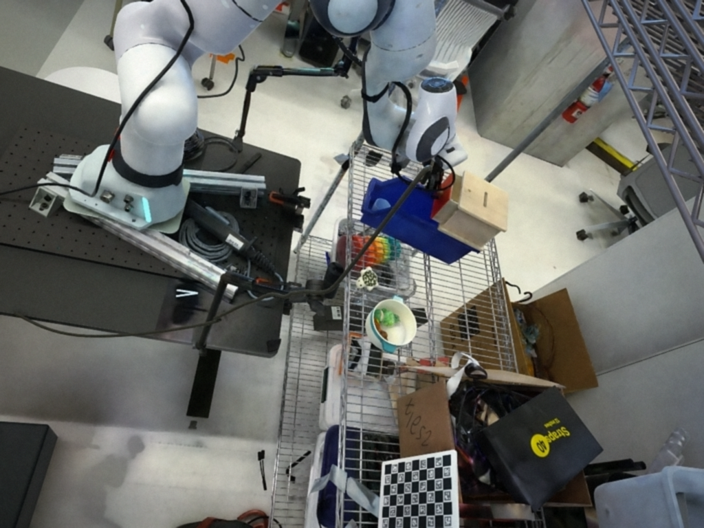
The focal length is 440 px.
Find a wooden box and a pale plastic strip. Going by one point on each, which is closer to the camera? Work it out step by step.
Wooden box: pixel (478, 207), depth ≈ 116.8 cm
Pale plastic strip: pixel (363, 499), depth ≈ 93.0 cm
Depths: 93.0 < 116.8
Closer: pale plastic strip
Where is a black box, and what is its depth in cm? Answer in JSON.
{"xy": [536, 458], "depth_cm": 83.5}
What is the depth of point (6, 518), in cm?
108.2
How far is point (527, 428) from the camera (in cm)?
87.2
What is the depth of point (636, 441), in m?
1.526
